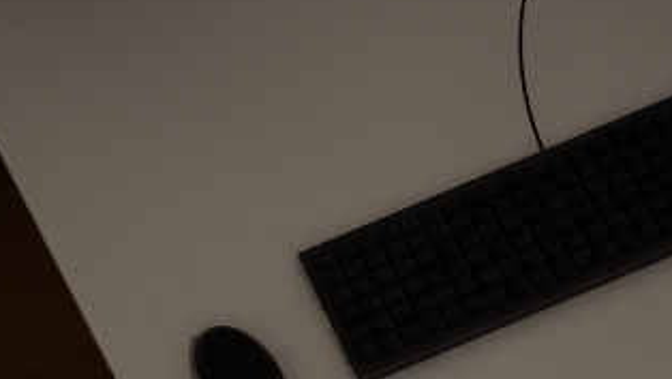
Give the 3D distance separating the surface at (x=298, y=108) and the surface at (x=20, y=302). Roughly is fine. Looks like 0.9 m.
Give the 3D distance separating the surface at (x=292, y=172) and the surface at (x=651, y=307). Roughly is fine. Looks like 0.3 m.
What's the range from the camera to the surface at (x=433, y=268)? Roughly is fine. The depth is 2.4 m.
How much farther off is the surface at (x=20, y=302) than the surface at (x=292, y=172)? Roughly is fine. The surface at (x=20, y=302) sits 0.8 m further back.
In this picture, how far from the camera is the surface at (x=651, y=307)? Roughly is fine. Close to 2.4 m.
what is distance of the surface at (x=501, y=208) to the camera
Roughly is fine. Around 2.4 m.
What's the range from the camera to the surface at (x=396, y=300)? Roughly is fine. The camera is 2.4 m from the surface at (x=396, y=300).
